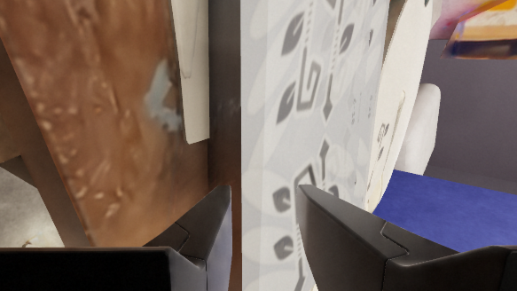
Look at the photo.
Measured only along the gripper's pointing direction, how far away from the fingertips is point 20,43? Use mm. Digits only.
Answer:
8
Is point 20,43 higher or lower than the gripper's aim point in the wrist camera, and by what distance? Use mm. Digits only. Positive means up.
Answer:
49
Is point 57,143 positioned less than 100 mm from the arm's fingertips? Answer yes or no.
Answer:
yes
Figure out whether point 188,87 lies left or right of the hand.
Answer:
left
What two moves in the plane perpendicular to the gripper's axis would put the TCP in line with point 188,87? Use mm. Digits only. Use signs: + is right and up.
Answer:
-30, 26
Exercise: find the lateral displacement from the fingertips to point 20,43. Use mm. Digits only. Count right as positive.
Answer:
-76
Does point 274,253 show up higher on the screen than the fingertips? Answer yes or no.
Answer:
no
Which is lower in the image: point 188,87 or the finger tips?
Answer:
the finger tips
